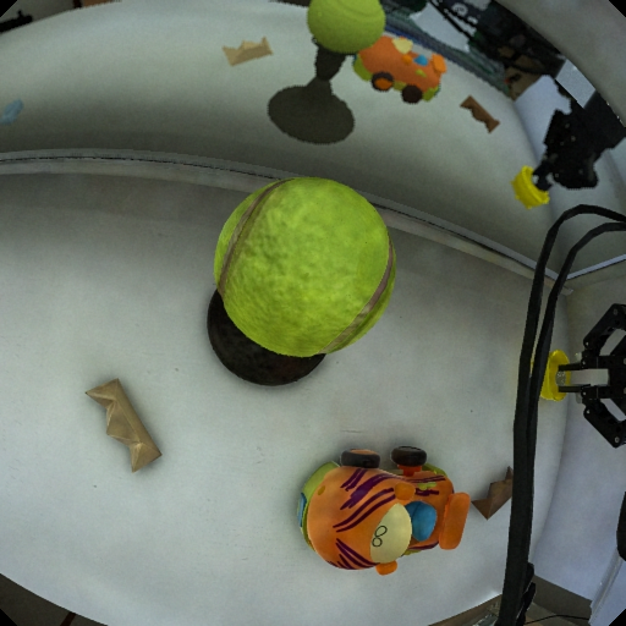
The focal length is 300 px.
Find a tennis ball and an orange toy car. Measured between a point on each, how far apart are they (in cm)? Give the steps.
Tennis ball: at (336, 245), depth ≈ 7.4 cm
Orange toy car: at (374, 514), depth ≈ 15.1 cm
Offset in the image plane ≈ 14.5 cm
Depth offset = 15.1 − 7.4 = 7.7 cm
Total distance = √(offset in the image plane² + depth offset²) = √(14.5² + 7.7²) = 16.4 cm
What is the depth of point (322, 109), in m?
0.149
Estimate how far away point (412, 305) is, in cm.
25.1
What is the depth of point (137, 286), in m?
0.198
